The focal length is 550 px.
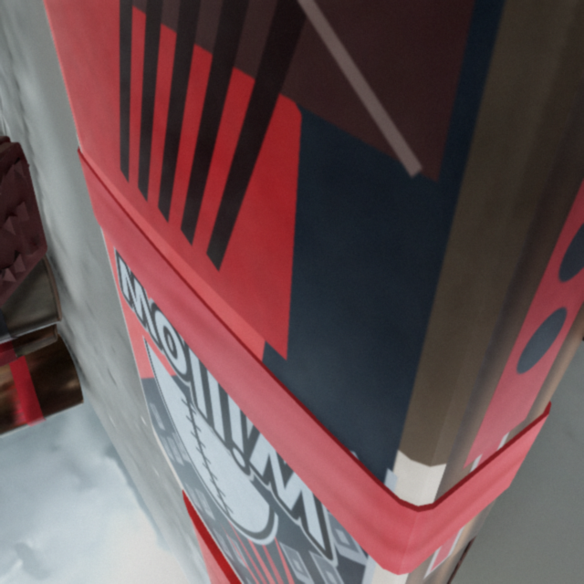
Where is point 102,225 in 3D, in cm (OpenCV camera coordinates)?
(-4.7, -1.7, 13.9)

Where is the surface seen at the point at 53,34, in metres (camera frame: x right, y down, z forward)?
(-0.048, -0.052, 0.112)

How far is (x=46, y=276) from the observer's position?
0.556m

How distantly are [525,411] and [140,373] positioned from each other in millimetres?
134

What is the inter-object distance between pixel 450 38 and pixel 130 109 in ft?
0.211

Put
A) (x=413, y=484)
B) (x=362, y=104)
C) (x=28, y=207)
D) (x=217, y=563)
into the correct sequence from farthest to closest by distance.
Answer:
1. (x=217, y=563)
2. (x=28, y=207)
3. (x=413, y=484)
4. (x=362, y=104)

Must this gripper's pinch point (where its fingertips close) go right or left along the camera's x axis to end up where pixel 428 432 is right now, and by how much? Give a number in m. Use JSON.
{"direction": "right", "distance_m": 0.018}

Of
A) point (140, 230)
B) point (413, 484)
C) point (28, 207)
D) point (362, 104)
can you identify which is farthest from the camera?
point (140, 230)

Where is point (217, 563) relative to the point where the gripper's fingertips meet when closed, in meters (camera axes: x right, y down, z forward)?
(-0.021, 0.103, 0.081)

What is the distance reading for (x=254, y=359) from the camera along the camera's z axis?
0.087 meters

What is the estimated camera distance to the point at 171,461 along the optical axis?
0.193 m

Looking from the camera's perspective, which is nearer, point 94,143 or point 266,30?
point 266,30

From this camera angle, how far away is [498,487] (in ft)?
0.287

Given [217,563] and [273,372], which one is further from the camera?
[217,563]

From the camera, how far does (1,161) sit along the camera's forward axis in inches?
3.25

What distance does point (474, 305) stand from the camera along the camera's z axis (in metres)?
0.048

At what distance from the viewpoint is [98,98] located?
10.1 centimetres

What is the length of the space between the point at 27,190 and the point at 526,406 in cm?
8.2

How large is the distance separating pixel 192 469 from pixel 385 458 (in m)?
0.108

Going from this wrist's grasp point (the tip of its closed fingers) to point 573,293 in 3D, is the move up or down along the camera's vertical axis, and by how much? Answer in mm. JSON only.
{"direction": "down", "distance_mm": 17}

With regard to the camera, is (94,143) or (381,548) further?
(94,143)

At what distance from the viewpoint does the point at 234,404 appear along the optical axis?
4.16 inches

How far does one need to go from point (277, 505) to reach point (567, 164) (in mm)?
89

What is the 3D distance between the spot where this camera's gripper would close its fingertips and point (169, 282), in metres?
0.029

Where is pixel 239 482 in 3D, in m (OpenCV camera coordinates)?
(-0.012, 0.043, 0.125)

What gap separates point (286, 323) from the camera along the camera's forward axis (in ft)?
0.243
